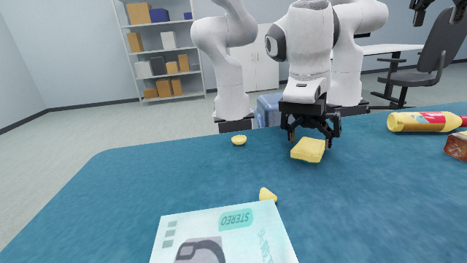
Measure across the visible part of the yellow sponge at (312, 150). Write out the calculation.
Real size: about 7.8 cm
Opposite edges: (293, 147), (323, 153)
Size in pixels = sqrt((323 - 293)^2 + (153 - 147)^2) = 31 px
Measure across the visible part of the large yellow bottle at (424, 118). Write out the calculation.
Real size: about 5.7 cm
Opposite edges: (424, 111), (424, 131)
Size in pixels = 131 - 111 = 20 px
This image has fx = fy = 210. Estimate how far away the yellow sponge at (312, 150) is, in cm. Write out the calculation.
Distance from the camera = focal length * real size / size in pixels = 210 * 7.8 / 31 = 52.8 cm
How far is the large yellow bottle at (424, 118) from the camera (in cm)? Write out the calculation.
Distance from the camera = focal length * real size / size in pixels = 210 * 5.7 / 20 = 59.9 cm
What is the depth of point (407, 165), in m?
0.50
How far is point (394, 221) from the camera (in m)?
0.37
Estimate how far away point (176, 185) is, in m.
0.52
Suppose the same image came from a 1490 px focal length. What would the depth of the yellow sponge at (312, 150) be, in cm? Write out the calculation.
Distance from the camera = focal length * real size / size in pixels = 1490 * 7.8 / 31 = 374.9 cm
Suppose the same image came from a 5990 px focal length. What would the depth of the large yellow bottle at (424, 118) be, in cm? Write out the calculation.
Distance from the camera = focal length * real size / size in pixels = 5990 * 5.7 / 20 = 1707.2 cm
